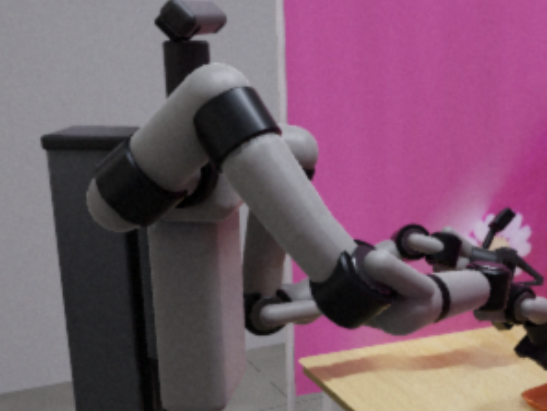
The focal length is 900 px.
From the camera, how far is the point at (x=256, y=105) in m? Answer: 1.03 m
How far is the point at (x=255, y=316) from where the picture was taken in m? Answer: 1.46 m
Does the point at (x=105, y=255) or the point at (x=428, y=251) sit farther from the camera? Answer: the point at (x=428, y=251)
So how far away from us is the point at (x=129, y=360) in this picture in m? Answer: 1.28 m
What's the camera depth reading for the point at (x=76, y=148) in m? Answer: 1.23 m
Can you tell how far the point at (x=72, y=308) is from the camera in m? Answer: 1.28 m
